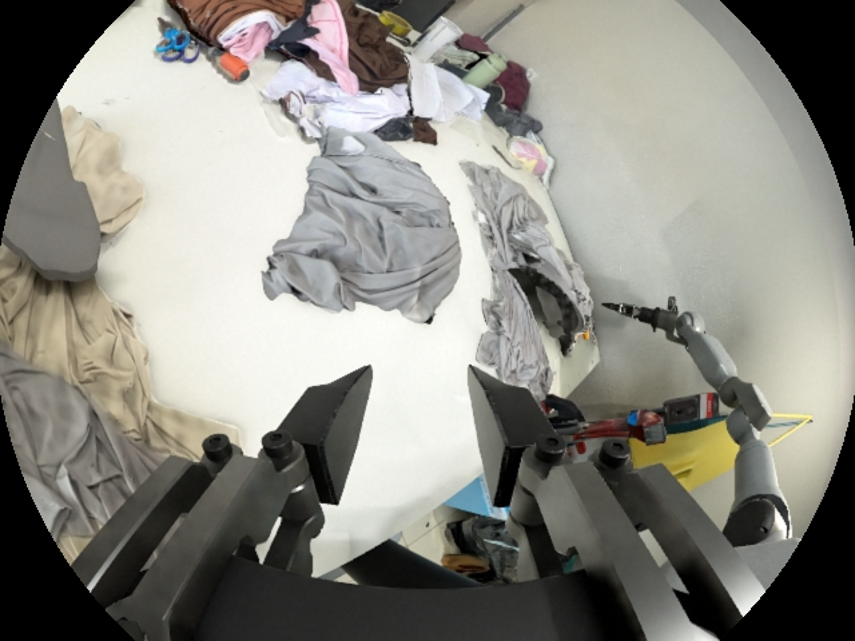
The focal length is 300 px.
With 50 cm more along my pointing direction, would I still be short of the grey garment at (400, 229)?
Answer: No.
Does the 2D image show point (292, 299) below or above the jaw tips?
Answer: In the 2D image, point (292, 299) is above the jaw tips.
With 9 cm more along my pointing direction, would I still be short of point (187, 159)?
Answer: Yes.
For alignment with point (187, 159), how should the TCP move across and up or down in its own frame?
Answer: The sideways and vertical offset from the gripper's axis to point (187, 159) is 31.0 cm to the left and 18.6 cm up.
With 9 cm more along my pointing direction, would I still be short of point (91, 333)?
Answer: No.
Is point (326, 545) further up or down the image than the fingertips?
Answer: Point (326, 545) is further down in the image.
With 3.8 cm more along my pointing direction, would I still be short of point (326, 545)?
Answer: Yes.
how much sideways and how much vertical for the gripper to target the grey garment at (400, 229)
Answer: Adjust 3.2 cm to the left and 6.8 cm up.
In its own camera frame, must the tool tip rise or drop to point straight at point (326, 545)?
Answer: The answer is down.
